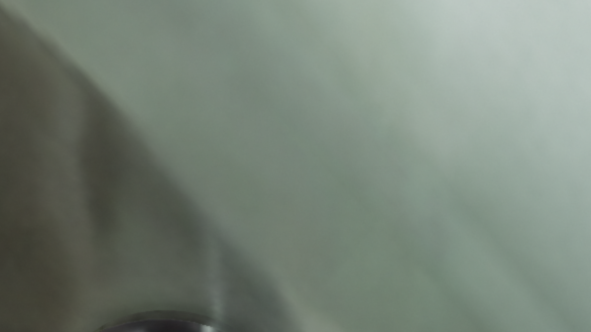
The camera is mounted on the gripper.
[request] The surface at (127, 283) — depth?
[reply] 11 centimeters
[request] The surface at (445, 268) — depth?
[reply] 11 centimeters
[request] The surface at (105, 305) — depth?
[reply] 11 centimeters
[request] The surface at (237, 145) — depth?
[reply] 10 centimeters
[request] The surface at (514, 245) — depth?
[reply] 12 centimeters
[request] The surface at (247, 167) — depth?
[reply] 11 centimeters
